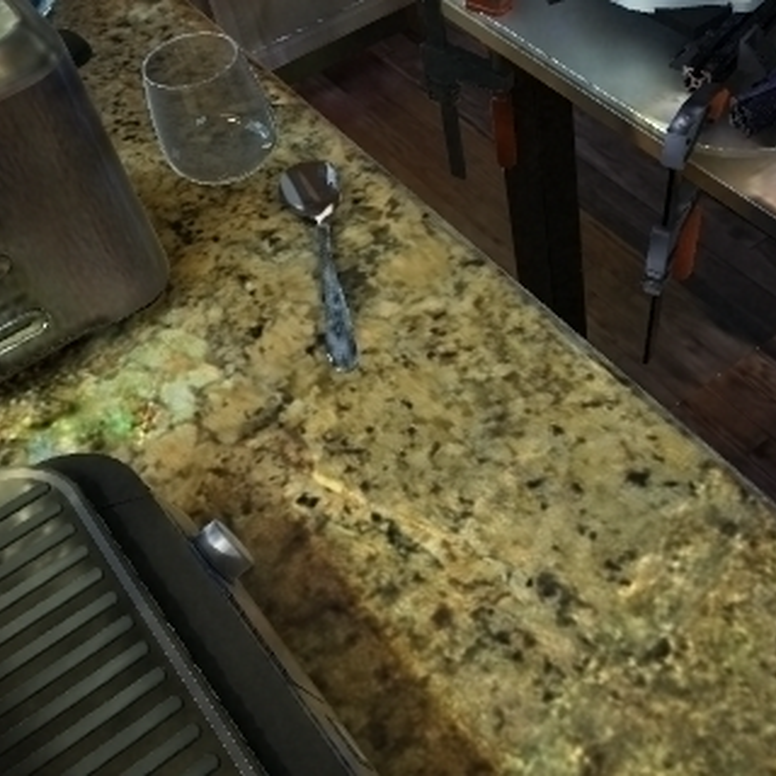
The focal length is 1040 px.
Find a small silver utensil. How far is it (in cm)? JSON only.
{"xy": [314, 187], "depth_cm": 74.5}
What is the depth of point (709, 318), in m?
1.857
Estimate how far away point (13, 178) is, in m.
0.566
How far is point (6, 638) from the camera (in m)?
0.435
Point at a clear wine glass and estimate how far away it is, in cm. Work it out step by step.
Pixel: (238, 134)
Endpoints: (185, 34), (234, 181)
Size in pixels = sqrt((234 - 185)^2 + (181 - 34)^2) = 155 px
Real size ≈ 10.8 cm
Depth = focal length * real size / size in pixels = 1040 * 10.8 / 155 = 72.5 cm
